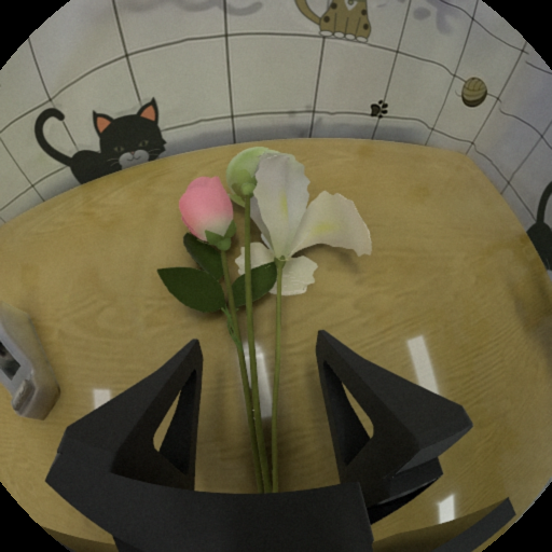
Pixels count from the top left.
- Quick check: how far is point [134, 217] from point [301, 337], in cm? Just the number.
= 21.1
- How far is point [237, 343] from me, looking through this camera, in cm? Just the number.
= 15.2
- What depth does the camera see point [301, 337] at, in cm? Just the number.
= 17.2
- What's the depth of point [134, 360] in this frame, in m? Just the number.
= 0.155
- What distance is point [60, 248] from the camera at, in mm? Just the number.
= 200
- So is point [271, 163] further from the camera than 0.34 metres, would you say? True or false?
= False
